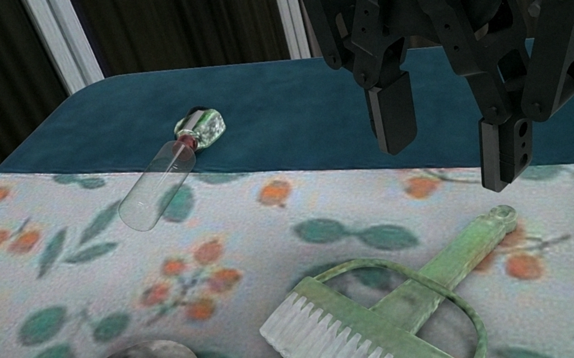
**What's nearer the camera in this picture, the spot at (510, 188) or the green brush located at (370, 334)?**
the green brush located at (370, 334)

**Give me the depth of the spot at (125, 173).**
around 51.2 centimetres

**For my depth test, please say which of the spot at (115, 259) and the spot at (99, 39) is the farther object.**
the spot at (99, 39)

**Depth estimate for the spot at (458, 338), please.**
around 31.7 centimetres

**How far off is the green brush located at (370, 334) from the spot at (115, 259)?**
around 19.2 centimetres

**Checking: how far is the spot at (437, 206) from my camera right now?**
around 39.8 centimetres

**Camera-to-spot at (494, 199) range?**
around 39.1 centimetres

